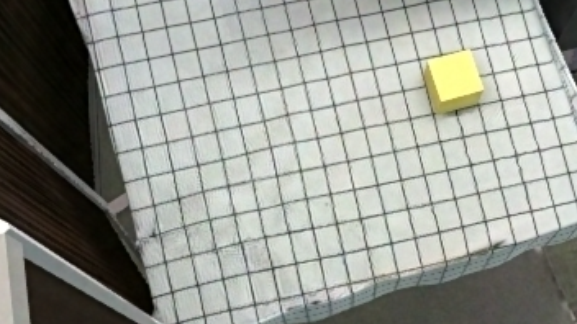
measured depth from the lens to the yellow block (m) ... 1.58
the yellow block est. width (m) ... 0.09
